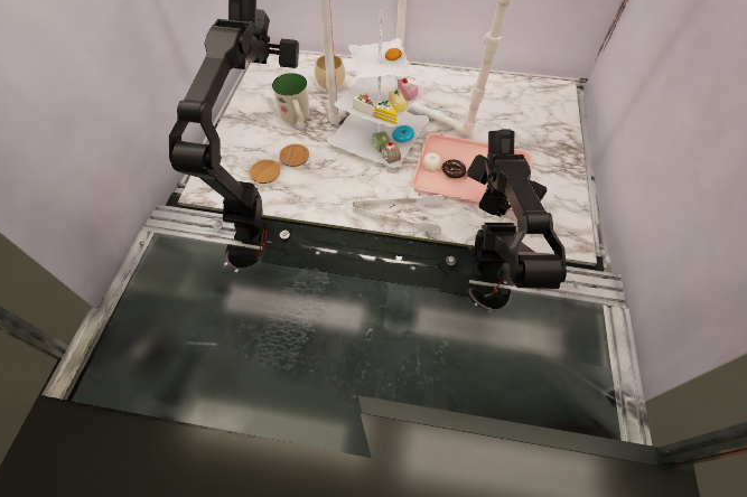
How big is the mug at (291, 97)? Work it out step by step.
True size ≈ 15.0 cm
Edges: (288, 72), (295, 123)
Size in pixels = √((295 - 288)² + (123 - 72)²) = 51 px
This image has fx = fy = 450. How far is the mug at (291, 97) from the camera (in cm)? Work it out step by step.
Distance = focal length × true size / size in pixels = 450 × 15.0 / 51 = 132.4 cm
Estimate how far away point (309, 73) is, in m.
1.536
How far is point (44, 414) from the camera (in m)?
0.942
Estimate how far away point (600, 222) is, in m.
1.242
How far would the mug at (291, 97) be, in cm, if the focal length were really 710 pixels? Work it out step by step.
Distance = focal length × true size / size in pixels = 710 × 15.0 / 51 = 208.8 cm
